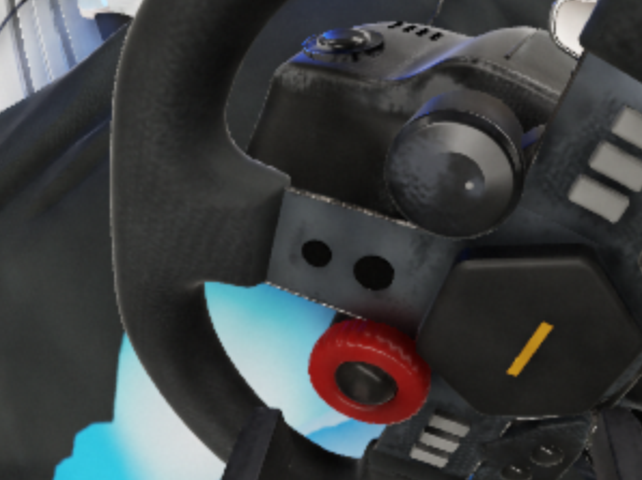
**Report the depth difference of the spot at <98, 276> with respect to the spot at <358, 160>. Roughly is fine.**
10 cm

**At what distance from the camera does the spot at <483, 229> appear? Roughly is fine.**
12 cm

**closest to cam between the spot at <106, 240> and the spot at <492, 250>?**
the spot at <492, 250>

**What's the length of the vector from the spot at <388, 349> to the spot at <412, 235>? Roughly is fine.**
3 cm

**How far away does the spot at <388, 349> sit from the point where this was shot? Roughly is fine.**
14 cm

